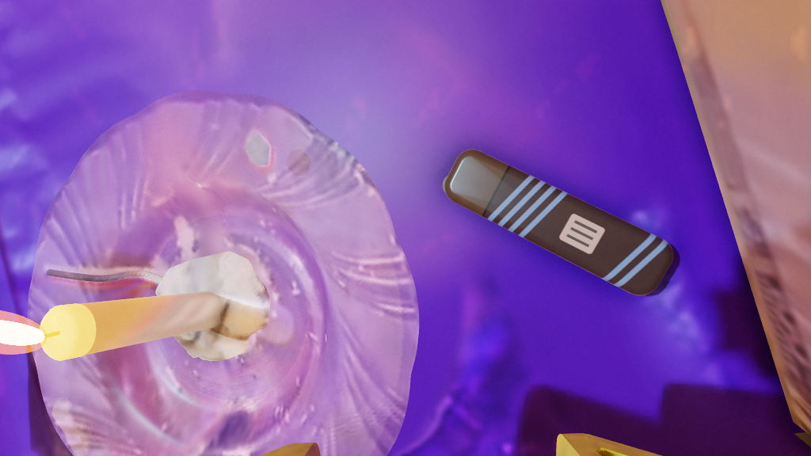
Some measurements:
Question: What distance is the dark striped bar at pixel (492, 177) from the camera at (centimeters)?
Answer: Around 16.2 centimeters.

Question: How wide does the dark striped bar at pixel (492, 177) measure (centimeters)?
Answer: Around 2.1 centimeters.

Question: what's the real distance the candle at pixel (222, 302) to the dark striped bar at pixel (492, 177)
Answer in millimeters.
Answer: Around 126 millimeters.

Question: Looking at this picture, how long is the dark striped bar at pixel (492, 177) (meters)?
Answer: Around 0.080 meters.

